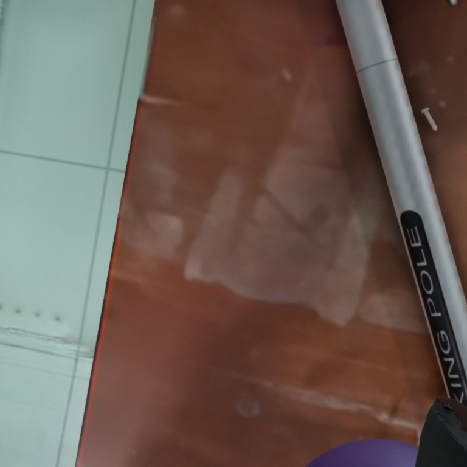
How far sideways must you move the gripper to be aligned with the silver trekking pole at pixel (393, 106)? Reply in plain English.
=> Probably 0.083 meters right.
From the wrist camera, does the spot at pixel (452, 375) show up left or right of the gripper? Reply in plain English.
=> Pretty sure it's right.
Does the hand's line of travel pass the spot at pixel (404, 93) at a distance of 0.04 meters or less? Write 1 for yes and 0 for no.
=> 0
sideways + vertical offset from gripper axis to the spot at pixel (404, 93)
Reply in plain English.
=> The alignment correction needed for the spot at pixel (404, 93) in the gripper's frame is 0.088 meters right and 0.020 meters down.
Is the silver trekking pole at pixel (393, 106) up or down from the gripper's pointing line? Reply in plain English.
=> Move the gripper down.
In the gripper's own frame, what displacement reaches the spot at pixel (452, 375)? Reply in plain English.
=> It's 0.115 meters right, 0.132 meters down and 0.165 meters forward.
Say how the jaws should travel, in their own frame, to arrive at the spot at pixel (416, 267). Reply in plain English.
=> In the gripper frame, the offset from the fingertips to the spot at pixel (416, 267) is 0.098 meters right, 0.091 meters down and 0.190 meters forward.
